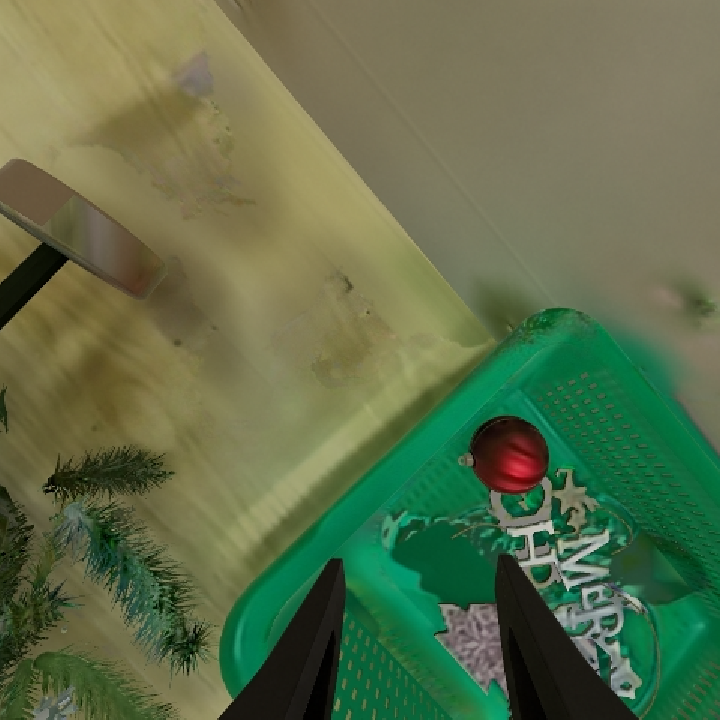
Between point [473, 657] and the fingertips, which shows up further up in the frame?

the fingertips

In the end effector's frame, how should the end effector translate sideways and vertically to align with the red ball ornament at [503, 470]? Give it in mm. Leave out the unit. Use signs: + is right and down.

(55, 77)

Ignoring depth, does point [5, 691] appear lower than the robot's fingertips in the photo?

yes

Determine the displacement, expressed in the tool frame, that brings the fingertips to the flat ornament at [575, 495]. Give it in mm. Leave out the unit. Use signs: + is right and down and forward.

(126, 138, 160)

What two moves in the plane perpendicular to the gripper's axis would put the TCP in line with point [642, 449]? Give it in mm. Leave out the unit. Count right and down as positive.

(146, 68)

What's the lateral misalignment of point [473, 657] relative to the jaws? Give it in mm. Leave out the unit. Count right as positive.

41

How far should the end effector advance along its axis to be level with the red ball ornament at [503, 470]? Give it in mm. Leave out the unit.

123

